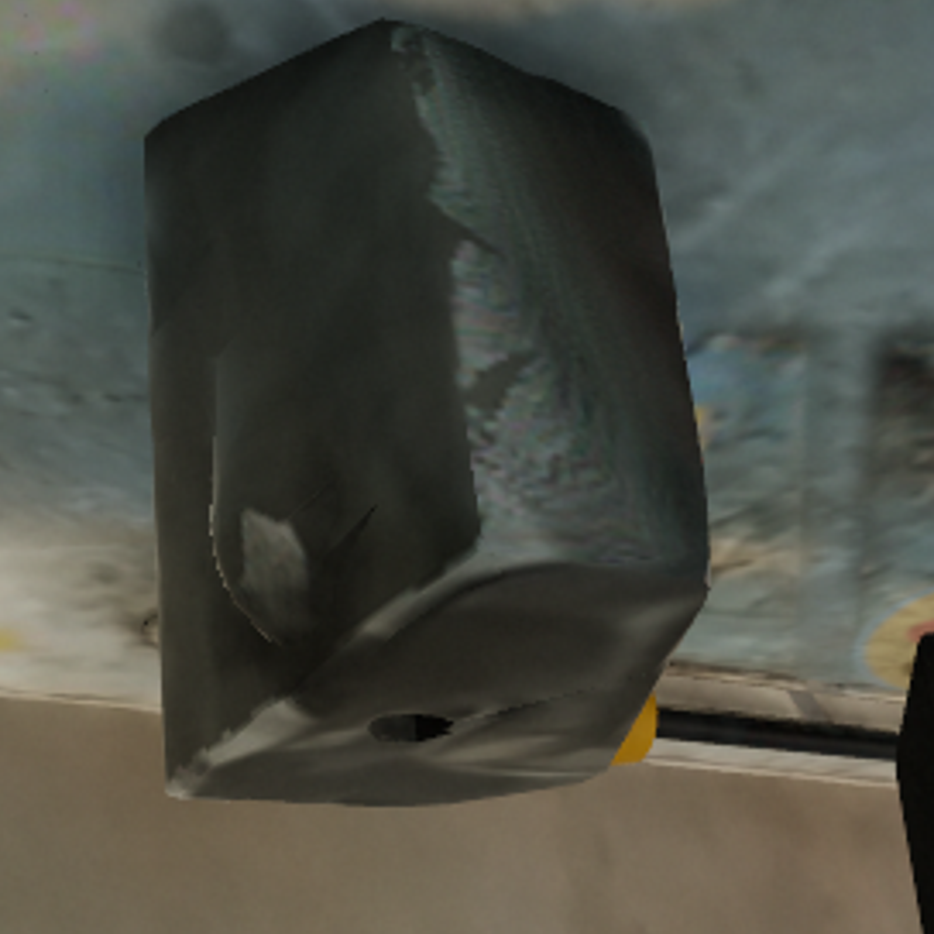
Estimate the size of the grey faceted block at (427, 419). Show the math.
True size ≈ 8.1 cm
Opposite edges: (412, 24), (442, 803)
Size in pixels = √((442 − 412)² + (803 − 24)²) = 780 px
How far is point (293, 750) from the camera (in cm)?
16.1
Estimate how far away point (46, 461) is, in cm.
22.4
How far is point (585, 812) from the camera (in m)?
0.36
